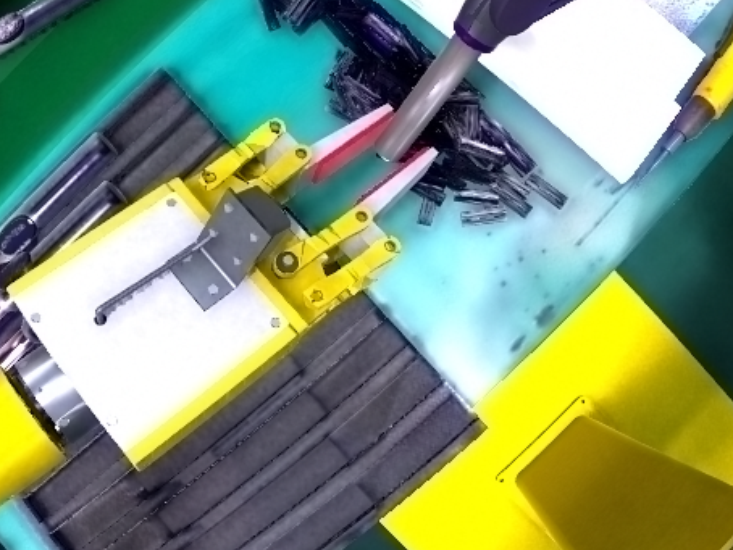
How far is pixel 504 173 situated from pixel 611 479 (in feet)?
1.210

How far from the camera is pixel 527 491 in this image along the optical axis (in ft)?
2.640

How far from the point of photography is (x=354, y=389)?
0.456 m

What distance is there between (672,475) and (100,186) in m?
0.545

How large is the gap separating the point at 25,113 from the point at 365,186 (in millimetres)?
312

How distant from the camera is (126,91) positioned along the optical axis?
0.495 meters

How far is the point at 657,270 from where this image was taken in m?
1.183

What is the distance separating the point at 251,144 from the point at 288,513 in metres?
0.273

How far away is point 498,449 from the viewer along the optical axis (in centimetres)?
90.6

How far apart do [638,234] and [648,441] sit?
55.9 cm

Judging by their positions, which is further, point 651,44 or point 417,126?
point 651,44

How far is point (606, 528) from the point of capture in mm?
549

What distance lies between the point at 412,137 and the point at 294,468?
0.851 feet

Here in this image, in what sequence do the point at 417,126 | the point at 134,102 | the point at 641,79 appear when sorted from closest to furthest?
the point at 417,126 → the point at 641,79 → the point at 134,102

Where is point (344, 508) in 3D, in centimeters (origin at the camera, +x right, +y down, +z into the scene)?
(-1.3, 17.1, 44.9)

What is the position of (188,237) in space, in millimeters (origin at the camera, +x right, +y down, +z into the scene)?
(-77, -15, 272)

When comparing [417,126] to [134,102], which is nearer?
[417,126]

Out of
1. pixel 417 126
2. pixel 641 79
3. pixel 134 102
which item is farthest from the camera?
pixel 134 102

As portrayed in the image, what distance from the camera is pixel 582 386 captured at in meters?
0.906

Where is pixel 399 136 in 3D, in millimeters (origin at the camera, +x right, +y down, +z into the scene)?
(17, -70, 319)

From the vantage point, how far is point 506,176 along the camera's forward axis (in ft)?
1.530

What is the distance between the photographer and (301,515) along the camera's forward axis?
1.450 ft
